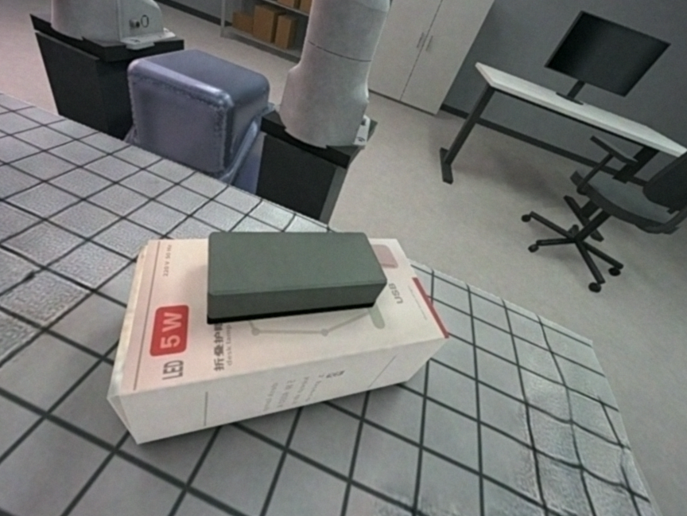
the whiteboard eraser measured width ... 2.1 inches
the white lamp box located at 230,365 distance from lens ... 6.4 inches
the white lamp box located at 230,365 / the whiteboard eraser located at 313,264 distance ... 2.8 inches
